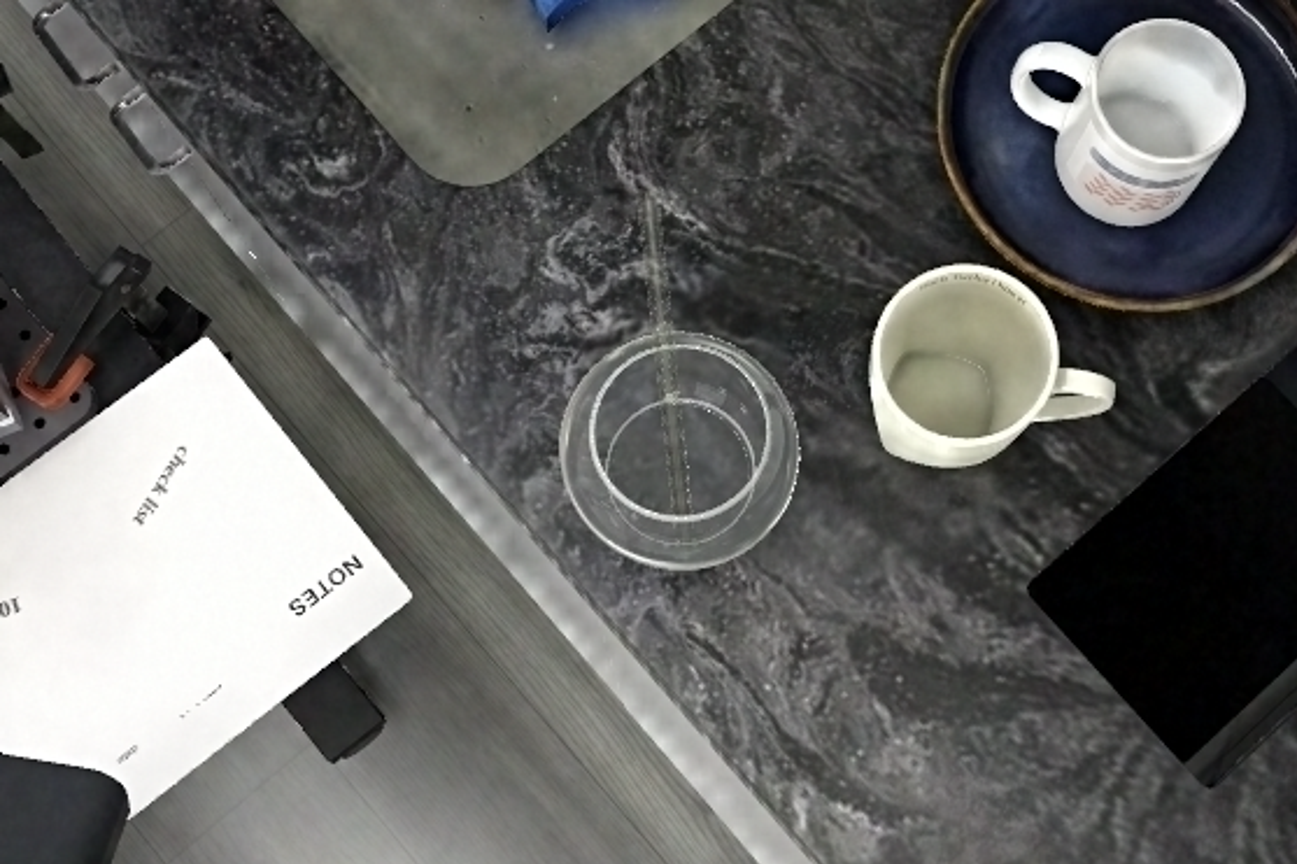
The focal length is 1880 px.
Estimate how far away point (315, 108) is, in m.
1.066
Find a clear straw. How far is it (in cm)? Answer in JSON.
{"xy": [650, 220], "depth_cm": 88.8}
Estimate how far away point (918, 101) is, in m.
1.080
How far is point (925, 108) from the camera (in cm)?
107.9
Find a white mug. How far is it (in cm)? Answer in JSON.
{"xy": [1139, 124], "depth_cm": 106.1}
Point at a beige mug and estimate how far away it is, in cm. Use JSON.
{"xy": [997, 348], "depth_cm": 94.6}
